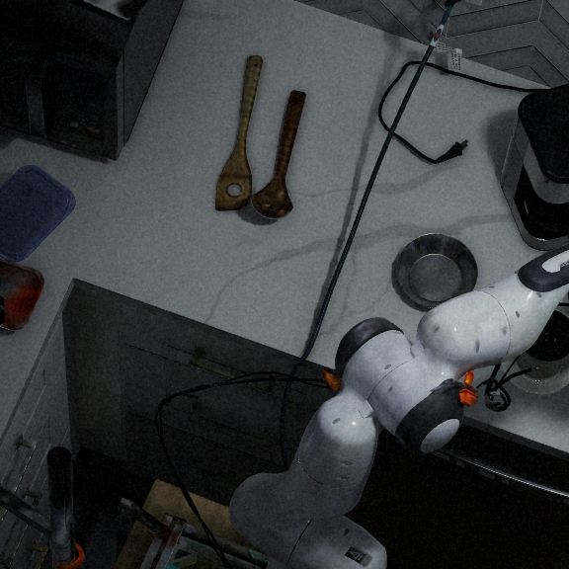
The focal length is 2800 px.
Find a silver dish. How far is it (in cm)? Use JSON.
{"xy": [426, 284], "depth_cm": 460.2}
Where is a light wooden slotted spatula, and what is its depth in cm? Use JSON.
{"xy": [243, 175], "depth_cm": 466.0}
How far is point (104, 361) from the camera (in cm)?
491.0
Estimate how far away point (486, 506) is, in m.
4.821
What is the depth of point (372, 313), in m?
4.572
